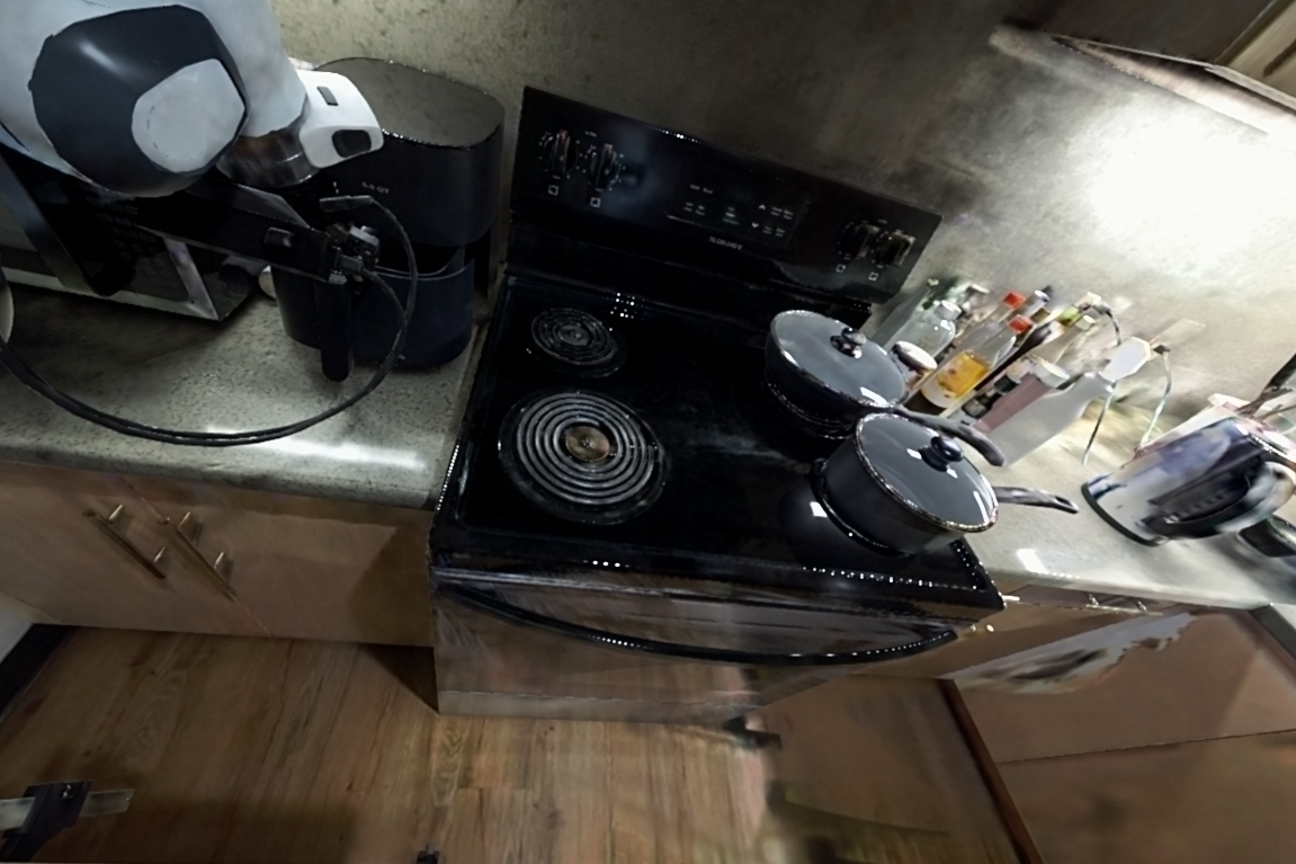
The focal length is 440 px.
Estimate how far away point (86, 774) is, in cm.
89.7
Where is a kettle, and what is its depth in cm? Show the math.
Location: (1219, 466)
Opposite edges: (1180, 437), (1223, 532)
Size in pixels = √((1223 - 1180)² + (532 - 437)²) = 104 px
Physical size ≈ 17.9 cm
Distance = focal length · physical size / size in pixels = 440 · 17.9 / 104 = 75.7 cm
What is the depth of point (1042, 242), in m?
0.934
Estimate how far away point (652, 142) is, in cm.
69.0
